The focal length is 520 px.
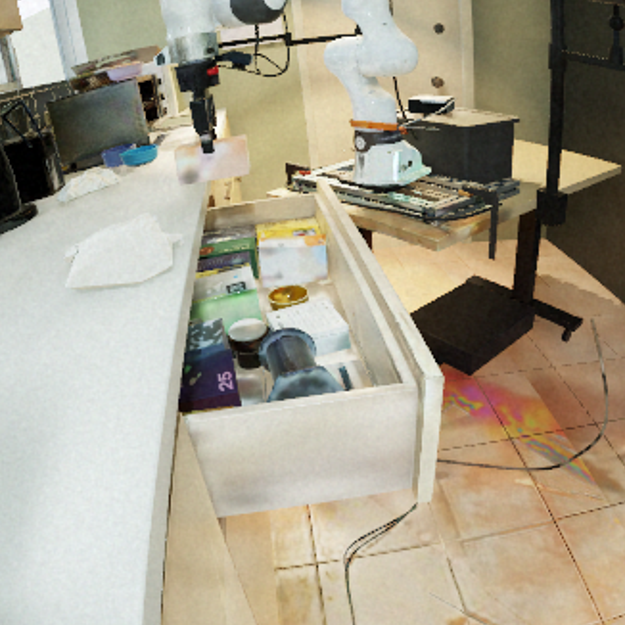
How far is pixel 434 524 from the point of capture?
4.389ft

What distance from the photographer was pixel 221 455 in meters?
0.537

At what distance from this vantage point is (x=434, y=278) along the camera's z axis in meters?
2.674

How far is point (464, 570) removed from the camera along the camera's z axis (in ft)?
3.912

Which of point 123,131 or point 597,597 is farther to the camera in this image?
point 123,131

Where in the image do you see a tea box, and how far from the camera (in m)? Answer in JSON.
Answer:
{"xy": [234, 148], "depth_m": 0.918}

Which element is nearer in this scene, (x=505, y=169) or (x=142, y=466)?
(x=142, y=466)

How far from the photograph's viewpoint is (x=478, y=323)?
187.0 cm

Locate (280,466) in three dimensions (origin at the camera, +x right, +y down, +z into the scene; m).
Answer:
(-0.035, 0.170, 0.556)

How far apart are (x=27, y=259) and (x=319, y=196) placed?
0.630m

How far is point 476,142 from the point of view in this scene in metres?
1.330

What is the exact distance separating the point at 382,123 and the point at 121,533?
117.1cm

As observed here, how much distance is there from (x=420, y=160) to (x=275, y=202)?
463 millimetres

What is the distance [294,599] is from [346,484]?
78.4cm

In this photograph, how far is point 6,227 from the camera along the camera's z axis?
1.031 meters

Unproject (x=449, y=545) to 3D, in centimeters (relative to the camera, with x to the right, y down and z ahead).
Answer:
(37.9, 61.4, 126.9)

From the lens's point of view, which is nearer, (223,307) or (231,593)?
(231,593)

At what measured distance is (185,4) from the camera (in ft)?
2.546
